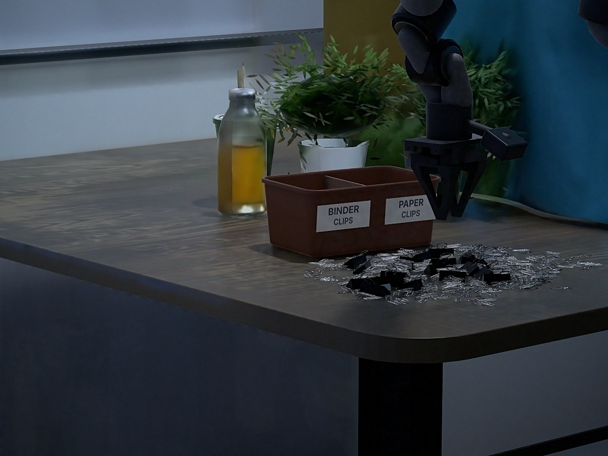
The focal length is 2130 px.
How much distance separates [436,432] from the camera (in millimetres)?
2452

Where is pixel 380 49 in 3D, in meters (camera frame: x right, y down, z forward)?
(0.113, -0.263, 3.138)

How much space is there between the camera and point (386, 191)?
272.6 centimetres

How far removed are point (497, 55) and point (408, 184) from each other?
0.38 m

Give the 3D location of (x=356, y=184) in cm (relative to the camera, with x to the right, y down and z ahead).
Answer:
(6.9, -5.7, 275.9)

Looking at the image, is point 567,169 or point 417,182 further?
point 567,169

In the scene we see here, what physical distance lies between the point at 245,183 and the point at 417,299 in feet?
1.95

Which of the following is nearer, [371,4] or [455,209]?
[455,209]

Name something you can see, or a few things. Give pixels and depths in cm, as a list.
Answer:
- bottle (243,179): 297.9 cm
- green plant (333,118): 300.9 cm

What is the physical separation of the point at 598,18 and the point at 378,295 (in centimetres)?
45.4

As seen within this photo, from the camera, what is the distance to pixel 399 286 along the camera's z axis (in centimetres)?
251.8

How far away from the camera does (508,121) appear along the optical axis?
9.975ft

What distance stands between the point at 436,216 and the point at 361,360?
51.33 inches

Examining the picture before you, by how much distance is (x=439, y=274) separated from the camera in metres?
2.55

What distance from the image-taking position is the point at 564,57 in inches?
116.30

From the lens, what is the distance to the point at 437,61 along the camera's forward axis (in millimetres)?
2575

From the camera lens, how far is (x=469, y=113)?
2.63 metres
